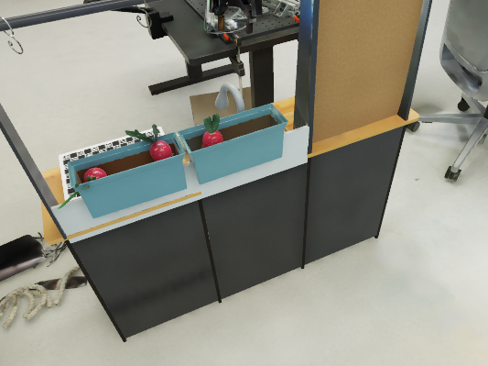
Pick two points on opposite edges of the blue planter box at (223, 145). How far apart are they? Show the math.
True size: about 25.1 cm
Edge pixels: (188, 158), (285, 125)
Apparent size = sqrt((285 - 188)^2 + (158 - 125)^2) = 102 px
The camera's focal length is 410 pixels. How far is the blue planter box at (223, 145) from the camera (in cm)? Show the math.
Distance = focal length * true size / apparent size = 410 * 25.1 / 102 = 100.9 cm
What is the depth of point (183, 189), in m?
1.03
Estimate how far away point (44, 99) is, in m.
2.58
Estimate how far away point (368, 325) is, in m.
1.40
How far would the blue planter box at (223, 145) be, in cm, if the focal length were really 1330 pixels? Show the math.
Distance = focal length * true size / apparent size = 1330 * 25.1 / 102 = 327.3 cm
